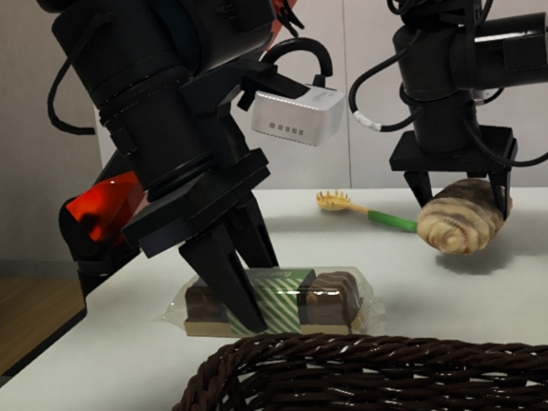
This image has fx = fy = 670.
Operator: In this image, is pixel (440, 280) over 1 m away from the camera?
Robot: no
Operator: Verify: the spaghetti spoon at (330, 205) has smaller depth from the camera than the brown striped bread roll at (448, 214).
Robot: no
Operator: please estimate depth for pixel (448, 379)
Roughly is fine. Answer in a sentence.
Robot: Measured from the camera, pixel (448, 379) is 0.30 m away.
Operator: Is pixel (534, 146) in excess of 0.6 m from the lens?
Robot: yes
